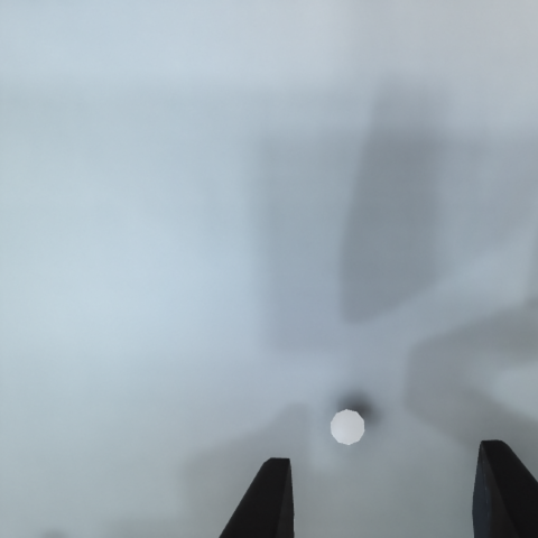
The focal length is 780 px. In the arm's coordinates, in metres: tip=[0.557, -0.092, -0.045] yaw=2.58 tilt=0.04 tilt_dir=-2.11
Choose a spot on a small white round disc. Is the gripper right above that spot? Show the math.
Small white round disc: at (348, 434)
Spot straight below the gripper: (379, 365)
Error right in the image ≈ -0.004 m
Error up in the image ≈ -0.010 m
Image right, in the arm's axes = (cos(yaw), sin(yaw)) = (cos(2.58), sin(2.58)) = (-0.846, 0.533)
Image up, in the arm's axes = (-sin(yaw), cos(yaw)) = (-0.533, -0.846)
Move = error right × image right + error up × image up = -0.004 × (-0.846, 0.533) + (-0.010) × (-0.533, -0.846) = (0.009, 0.006) m
Goal = tip + move = (0.557, -0.092) + (0.009, 0.006) = (0.566, -0.086) m
Distance to move = √(0.009² + 0.006²) = 0.011 m
Lined up (within 0.02 m)? 0.011 < 0.02, so yes
